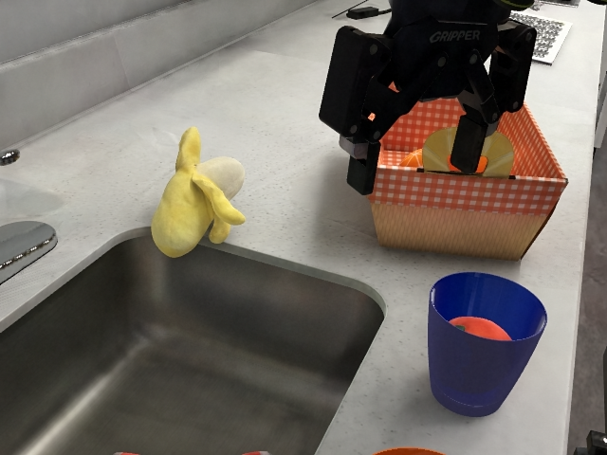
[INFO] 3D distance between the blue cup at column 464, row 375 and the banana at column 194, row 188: 31 cm
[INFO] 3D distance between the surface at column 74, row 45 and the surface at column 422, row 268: 52 cm
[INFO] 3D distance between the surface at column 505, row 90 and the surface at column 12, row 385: 45 cm
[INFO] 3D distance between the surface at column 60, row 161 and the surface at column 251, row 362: 31 cm
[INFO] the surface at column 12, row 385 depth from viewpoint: 57 cm
